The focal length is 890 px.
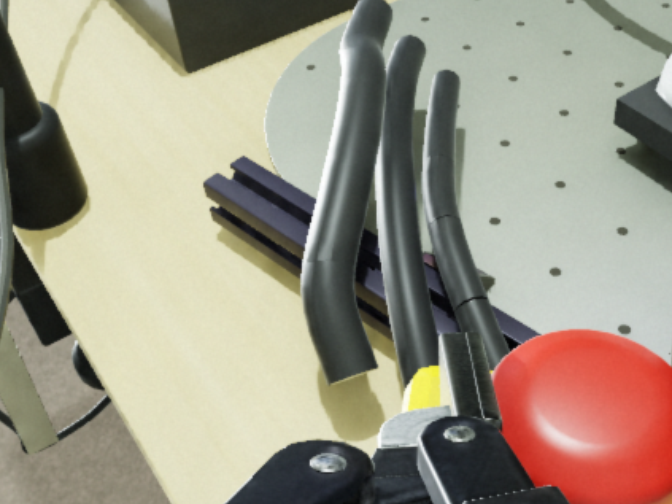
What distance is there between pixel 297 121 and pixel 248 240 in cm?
9.4

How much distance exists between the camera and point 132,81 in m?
0.520

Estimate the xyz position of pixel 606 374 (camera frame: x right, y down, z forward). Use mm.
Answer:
(47, 21, 151)

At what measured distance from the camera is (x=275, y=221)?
378 mm

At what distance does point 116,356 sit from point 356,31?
0.180 metres

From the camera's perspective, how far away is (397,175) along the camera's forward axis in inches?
14.10

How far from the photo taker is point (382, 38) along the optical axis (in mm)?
419

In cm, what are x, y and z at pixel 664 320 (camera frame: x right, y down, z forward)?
(13.3, 2.8, 35.1)

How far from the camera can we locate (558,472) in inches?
5.56

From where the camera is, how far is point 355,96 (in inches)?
14.39

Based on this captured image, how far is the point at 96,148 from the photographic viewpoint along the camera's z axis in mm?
478

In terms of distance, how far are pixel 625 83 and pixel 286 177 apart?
190 mm

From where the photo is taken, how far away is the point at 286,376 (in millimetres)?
360

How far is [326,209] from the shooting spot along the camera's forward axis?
336 mm

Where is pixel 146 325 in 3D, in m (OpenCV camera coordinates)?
(-0.079, 0.031, 0.387)
